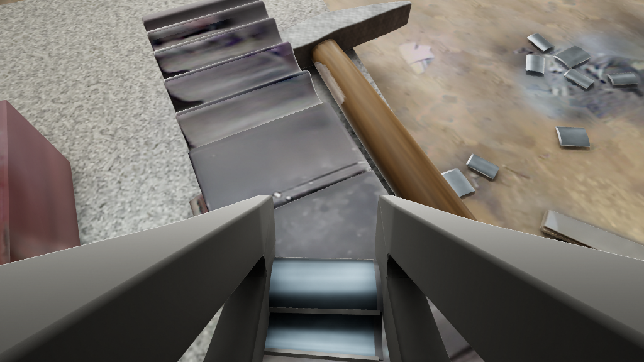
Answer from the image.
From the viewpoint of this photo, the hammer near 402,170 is 0.238 m away.
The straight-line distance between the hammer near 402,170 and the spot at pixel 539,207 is 0.131 m.
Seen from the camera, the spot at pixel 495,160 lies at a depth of 0.310 m.
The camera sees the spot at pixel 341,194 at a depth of 0.125 m.
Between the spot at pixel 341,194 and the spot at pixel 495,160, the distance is 0.234 m.
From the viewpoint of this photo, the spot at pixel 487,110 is 0.338 m away.
